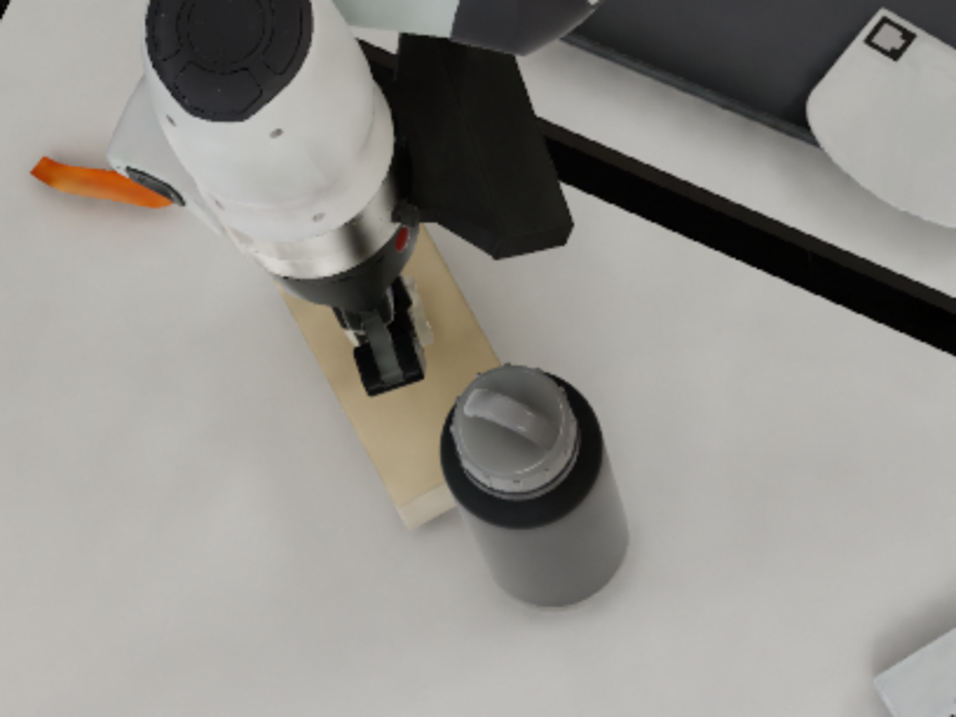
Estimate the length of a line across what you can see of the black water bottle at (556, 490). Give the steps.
Actual size ≈ 7.1 cm
Edge pixels: (464, 523), (613, 470)
Size in the image = √((613 - 464)² + (523 - 470)²) = 158 px
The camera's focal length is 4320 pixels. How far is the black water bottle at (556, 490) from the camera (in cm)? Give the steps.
Depth = focal length · actual size / size in the image = 4320 · 7.1 / 158 = 194.1 cm
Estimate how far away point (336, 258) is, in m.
1.852
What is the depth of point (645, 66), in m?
2.106
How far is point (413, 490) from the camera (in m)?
2.049
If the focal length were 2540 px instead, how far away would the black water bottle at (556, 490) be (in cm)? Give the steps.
Depth = focal length · actual size / size in the image = 2540 · 7.1 / 158 = 114.1 cm
